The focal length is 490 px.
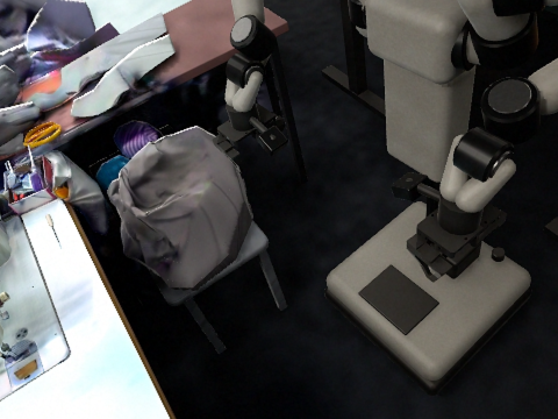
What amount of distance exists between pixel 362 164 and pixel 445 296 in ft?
2.77

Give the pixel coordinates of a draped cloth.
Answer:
[226,213]

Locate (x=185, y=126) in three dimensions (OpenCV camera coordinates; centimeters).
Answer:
(-48.5, -43.3, 257.8)

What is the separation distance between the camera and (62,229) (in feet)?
3.98

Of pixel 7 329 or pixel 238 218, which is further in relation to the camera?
pixel 238 218

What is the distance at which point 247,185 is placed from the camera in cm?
221.1

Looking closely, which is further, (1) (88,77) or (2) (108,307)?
(1) (88,77)

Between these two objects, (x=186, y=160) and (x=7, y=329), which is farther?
(x=186, y=160)

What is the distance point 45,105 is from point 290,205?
0.99 m

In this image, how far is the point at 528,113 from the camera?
1.754 feet

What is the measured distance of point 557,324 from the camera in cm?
153.3

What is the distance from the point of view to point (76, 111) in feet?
4.77

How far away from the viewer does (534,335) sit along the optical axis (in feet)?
5.00

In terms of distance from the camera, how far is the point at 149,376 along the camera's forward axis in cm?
92.0

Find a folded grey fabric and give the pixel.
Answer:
(1, 129)

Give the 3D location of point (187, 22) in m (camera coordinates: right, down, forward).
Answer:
(-0.312, -0.642, 1.702)

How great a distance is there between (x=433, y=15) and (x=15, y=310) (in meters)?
1.01

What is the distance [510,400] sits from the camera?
141.8cm

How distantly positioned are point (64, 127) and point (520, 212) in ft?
5.27
